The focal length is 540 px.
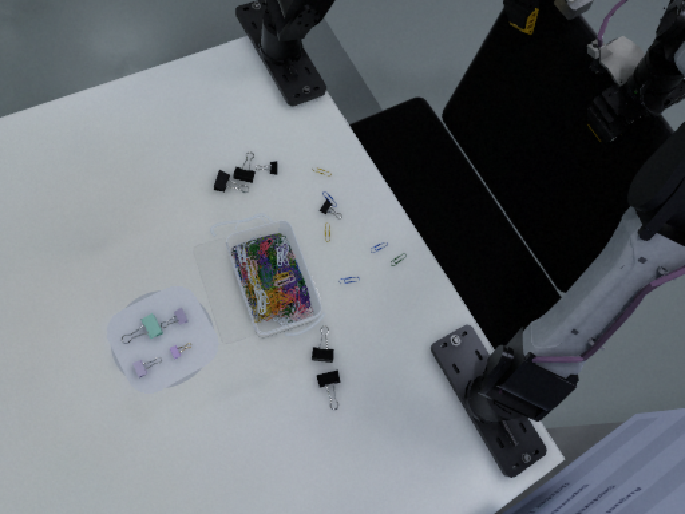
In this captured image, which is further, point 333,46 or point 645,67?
point 333,46

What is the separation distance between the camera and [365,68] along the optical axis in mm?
1861

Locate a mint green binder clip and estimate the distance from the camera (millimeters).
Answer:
[157, 329], 690 millimeters

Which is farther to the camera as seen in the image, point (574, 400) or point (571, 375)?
point (574, 400)

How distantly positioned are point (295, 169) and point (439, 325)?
31.5 cm

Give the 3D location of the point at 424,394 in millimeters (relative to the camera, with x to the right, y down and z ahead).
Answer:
(112, 187, 736)

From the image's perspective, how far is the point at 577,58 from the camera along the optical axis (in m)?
0.858

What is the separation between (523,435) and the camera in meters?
0.726

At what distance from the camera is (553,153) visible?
989 millimetres

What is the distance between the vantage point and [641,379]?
5.415ft

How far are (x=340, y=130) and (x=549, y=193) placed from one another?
451 millimetres

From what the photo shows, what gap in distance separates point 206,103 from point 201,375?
0.410 metres

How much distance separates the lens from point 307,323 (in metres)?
0.740

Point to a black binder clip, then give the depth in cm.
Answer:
(325,354), 72.1 cm

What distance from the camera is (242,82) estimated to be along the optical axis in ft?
2.794

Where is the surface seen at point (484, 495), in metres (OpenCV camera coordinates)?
(0.186, 0.311, 0.705)

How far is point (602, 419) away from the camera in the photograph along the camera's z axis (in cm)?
158.4

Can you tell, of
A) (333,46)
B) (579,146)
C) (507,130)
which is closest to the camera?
(579,146)

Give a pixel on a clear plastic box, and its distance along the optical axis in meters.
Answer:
(236,315), 0.681 meters

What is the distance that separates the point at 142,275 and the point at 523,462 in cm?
56.3
